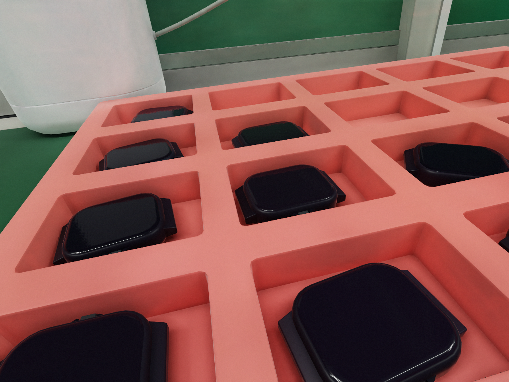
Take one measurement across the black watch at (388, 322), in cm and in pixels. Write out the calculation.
Physical size ≈ 6.6 cm
Endpoints: (278, 322), (460, 322)
Size in pixels = 460 - 278 = 182 px
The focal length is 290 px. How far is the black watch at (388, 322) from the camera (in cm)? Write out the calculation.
Depth = focal length · physical size / size in pixels = 290 · 6.6 / 182 = 10.5 cm
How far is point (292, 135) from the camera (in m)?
0.226
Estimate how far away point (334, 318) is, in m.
0.103
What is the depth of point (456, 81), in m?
0.278
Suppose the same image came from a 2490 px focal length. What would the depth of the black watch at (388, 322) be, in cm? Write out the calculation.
Depth = focal length · physical size / size in pixels = 2490 · 6.6 / 182 = 90.3 cm
